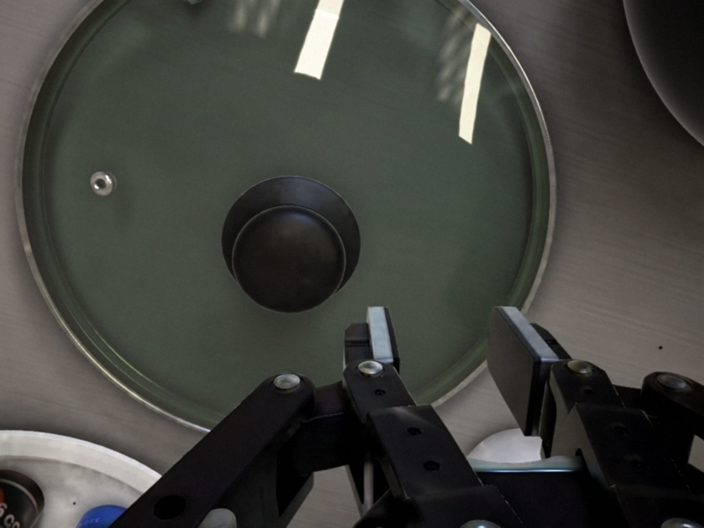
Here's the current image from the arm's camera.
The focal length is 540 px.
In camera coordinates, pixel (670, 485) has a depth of eight centimetres.
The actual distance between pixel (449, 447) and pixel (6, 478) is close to thirty-one centimetres.
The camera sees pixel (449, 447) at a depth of nine centimetres.
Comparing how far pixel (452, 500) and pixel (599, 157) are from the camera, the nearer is pixel (452, 500).
